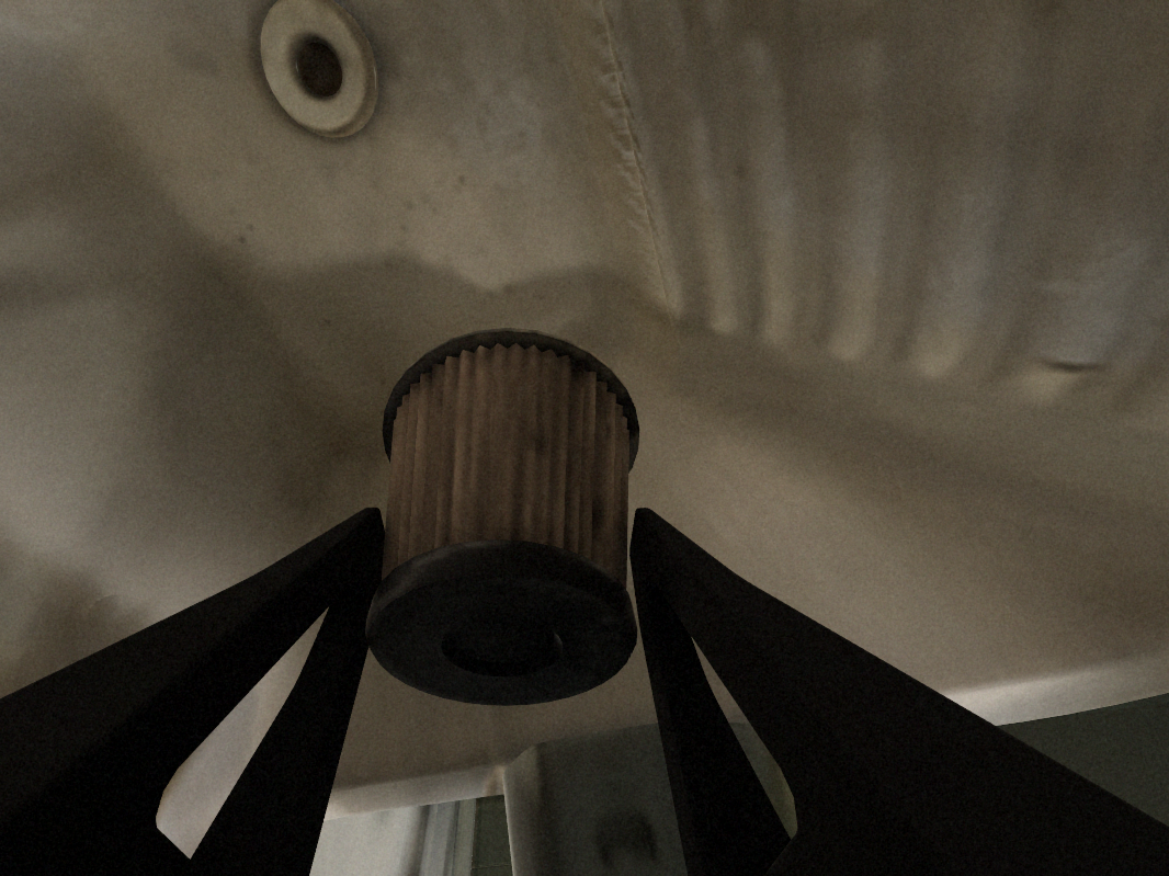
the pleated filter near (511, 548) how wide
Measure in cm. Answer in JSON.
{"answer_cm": 5.0}
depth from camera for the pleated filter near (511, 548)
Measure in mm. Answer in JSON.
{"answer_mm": 69}
